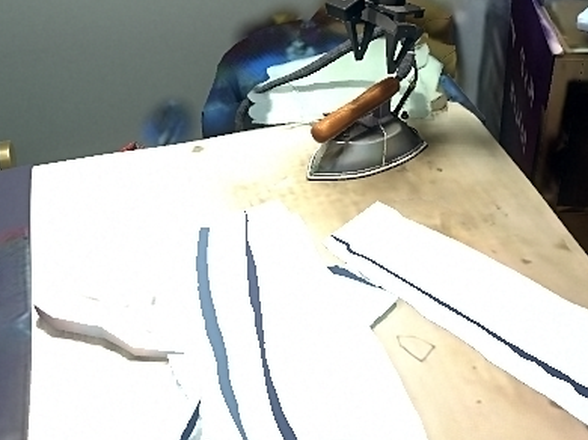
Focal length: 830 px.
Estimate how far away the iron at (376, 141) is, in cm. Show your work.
Actual span ≈ 12.4 cm
Edges: (350, 101), (394, 167)
Apparent span = √((394 − 350)² + (167 − 101)²) = 79 px
Distance = focal length × actual span ÷ apparent span = 830 × 12.4 ÷ 79 = 130.3 cm
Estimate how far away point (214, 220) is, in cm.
116.8
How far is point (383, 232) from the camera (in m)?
1.149
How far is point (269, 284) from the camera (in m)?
1.050
